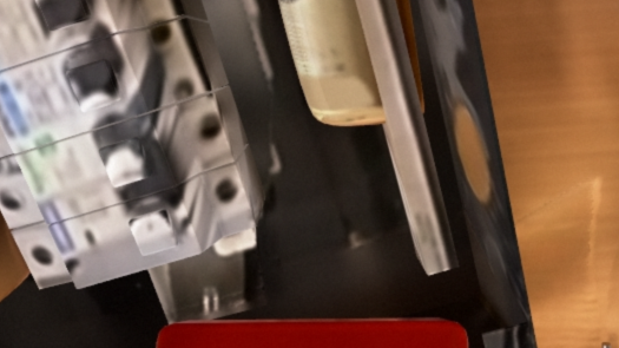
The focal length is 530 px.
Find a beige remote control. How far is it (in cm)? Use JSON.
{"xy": [316, 18], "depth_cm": 17.6}
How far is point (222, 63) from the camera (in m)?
0.20
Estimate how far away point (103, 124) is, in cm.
15.3
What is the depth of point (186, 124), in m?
0.16
